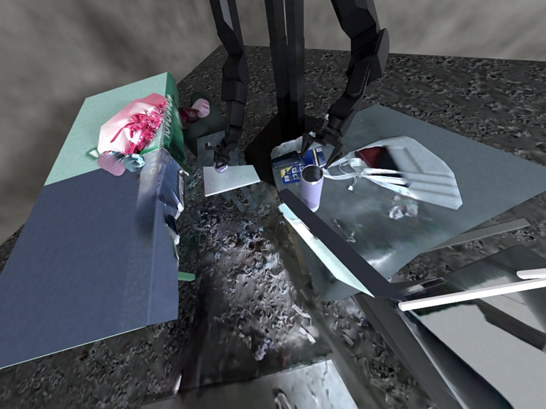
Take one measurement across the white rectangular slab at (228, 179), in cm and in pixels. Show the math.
Actual size ≈ 33.1 cm
Opposite edges: (204, 181), (259, 178)
Size in pixels = √((259 - 204)² + (181 - 178)²) = 55 px
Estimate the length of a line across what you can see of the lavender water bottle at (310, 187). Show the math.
Actual size ≈ 6.5 cm
Opposite edges: (300, 186), (321, 189)
Size in pixels = √((321 - 300)² + (189 - 186)²) = 21 px
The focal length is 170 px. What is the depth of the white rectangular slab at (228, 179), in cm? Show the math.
Depth = focal length · actual size / size in pixels = 170 · 33.1 / 55 = 102.3 cm
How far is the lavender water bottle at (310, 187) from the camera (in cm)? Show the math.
Depth = focal length · actual size / size in pixels = 170 · 6.5 / 21 = 52.6 cm
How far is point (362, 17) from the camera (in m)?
0.552
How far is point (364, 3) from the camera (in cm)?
51.4
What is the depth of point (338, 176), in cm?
71.7
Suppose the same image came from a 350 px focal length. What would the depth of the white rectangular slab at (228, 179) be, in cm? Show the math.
Depth = focal length · actual size / size in pixels = 350 · 33.1 / 55 = 210.6 cm
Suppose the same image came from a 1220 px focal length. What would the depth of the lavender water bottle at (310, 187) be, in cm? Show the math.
Depth = focal length · actual size / size in pixels = 1220 · 6.5 / 21 = 377.6 cm
